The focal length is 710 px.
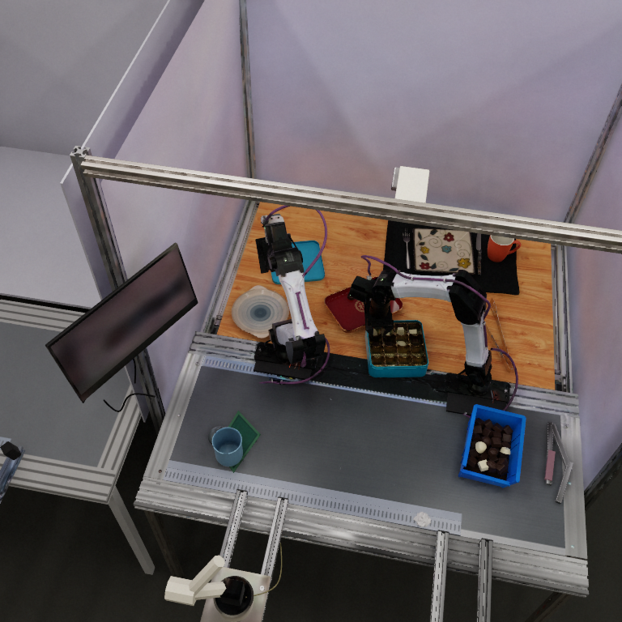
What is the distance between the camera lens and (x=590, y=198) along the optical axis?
95.70 inches

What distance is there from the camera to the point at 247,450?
2.066 meters

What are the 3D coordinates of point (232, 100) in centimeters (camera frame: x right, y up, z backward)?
(-25.6, 69.1, -231.0)

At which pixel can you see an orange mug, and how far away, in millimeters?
[499,249], 2469 millimeters

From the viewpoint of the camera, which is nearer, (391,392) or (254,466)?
(254,466)

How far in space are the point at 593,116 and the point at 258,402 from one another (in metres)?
1.413

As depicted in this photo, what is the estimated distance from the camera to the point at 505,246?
2457mm

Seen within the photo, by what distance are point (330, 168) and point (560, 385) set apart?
1.136 meters

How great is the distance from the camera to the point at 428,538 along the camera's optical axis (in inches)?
75.63

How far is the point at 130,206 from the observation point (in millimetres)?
1595

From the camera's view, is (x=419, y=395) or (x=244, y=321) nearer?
(x=419, y=395)

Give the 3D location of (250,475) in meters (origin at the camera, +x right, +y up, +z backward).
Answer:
(-0.173, -0.472, -2.021)

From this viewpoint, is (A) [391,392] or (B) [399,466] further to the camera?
(A) [391,392]

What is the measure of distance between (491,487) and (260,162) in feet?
4.774

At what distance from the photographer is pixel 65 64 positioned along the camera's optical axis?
250.8 cm

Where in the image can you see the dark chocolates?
(501, 466)

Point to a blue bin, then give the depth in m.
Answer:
[517, 439], 2.015 m

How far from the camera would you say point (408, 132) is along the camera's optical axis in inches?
97.06

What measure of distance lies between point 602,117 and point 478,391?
3.210ft

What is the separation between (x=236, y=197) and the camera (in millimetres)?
1324
